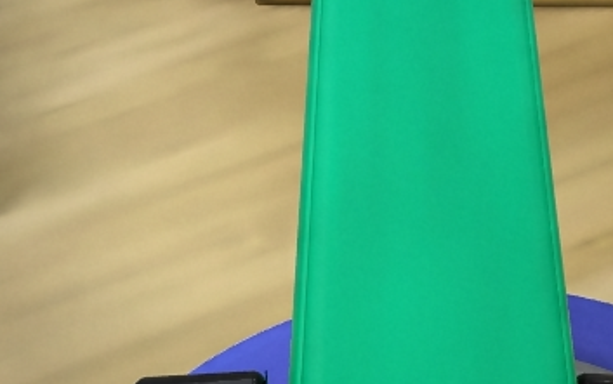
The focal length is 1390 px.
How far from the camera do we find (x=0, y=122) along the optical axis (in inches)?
10.80

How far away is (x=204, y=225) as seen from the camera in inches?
9.81

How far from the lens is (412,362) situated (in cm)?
7.1

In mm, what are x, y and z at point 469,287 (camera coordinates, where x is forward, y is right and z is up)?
(75, 9, -5)

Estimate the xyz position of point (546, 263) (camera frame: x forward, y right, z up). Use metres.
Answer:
(0.076, 0.013, -0.004)

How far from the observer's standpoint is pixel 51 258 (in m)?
0.247

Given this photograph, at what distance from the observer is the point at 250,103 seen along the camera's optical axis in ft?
0.890

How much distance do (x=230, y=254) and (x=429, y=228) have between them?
0.167m

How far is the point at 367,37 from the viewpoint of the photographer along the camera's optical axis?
8.9 cm

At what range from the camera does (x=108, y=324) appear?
23.5cm

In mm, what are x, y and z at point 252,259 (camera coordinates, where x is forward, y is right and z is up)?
(242, -9, -12)

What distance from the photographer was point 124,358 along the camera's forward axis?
22.9 cm

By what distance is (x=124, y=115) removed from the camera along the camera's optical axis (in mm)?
272

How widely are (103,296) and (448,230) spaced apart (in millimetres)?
168
